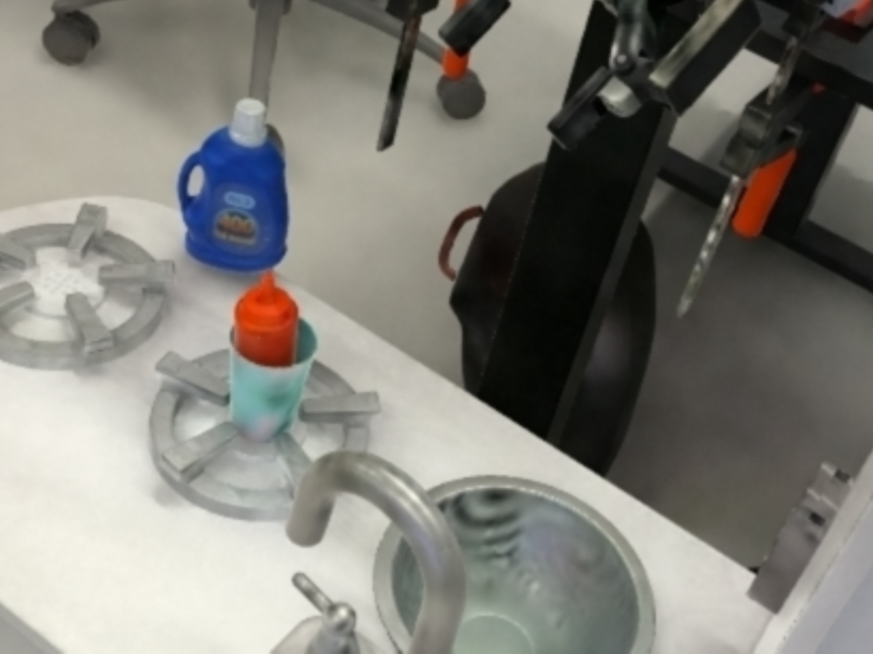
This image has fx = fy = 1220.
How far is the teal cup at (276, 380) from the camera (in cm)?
68.1
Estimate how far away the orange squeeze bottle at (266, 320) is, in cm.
67.8
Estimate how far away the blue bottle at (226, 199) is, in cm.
85.1
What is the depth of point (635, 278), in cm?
121.1
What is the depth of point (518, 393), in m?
1.106
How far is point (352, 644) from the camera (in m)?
0.593
